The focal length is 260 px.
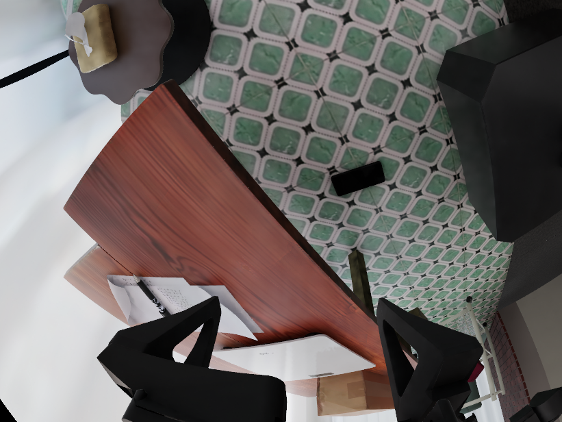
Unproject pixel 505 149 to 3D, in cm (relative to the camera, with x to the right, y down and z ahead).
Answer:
(50.0, -12.9, 40.0)

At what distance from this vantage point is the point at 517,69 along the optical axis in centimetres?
28.4

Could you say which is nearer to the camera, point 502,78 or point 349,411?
point 502,78

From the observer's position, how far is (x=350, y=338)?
1.320ft

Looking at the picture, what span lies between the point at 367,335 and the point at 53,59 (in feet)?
3.040

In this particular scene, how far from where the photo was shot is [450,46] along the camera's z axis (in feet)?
1.531

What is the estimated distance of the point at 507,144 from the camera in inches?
15.40

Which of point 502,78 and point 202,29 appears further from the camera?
point 202,29

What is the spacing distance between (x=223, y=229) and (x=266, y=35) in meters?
0.524

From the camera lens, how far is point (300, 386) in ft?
2.340

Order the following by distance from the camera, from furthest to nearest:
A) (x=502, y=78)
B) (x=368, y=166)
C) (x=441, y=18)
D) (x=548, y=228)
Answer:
(x=548, y=228), (x=368, y=166), (x=441, y=18), (x=502, y=78)

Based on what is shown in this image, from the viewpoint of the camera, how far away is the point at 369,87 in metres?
0.581

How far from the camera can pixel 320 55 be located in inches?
21.38

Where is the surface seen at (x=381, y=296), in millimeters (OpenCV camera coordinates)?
(513, 453, 1208)

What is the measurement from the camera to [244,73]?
589 millimetres

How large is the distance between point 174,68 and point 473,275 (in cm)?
162.1

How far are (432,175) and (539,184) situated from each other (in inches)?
14.22
